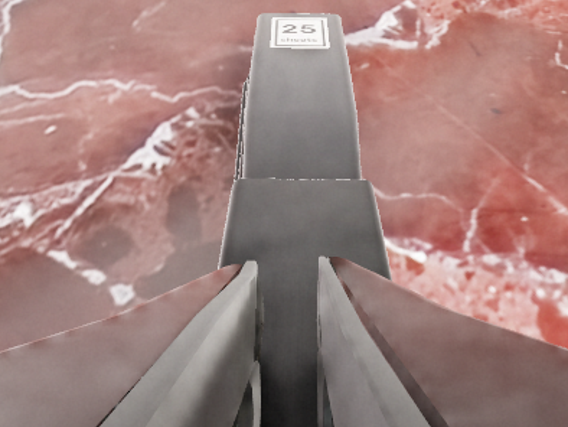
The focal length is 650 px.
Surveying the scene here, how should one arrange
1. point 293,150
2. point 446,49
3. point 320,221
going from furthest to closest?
point 446,49 > point 293,150 > point 320,221

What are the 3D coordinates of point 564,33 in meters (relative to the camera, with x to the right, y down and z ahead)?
(0.098, -0.062, 0.219)

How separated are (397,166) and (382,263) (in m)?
0.10

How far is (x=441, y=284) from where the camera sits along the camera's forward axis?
0.17 m

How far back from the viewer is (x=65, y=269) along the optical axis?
0.18 meters

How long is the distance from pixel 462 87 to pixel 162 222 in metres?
0.10

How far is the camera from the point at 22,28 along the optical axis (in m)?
0.22

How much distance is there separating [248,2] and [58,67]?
2.76 inches

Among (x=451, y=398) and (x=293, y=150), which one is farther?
(x=293, y=150)

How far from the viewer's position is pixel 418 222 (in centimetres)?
18.3

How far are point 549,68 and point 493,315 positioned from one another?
0.303ft

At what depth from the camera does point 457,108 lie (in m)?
0.20

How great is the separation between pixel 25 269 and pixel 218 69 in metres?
0.09

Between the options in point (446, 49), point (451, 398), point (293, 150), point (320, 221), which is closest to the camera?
point (451, 398)

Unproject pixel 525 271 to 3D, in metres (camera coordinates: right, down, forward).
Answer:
(0.065, 0.016, 0.175)

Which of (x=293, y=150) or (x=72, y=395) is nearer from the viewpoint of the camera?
(x=72, y=395)

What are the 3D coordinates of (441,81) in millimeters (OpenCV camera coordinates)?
(52, -43, 209)

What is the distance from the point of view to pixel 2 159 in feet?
0.64

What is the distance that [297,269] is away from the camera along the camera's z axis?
0.10 meters

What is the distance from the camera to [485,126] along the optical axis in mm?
199

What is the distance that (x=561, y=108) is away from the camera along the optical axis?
202mm

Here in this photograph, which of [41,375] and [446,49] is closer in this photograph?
[41,375]

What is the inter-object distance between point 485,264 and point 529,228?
1.8 cm
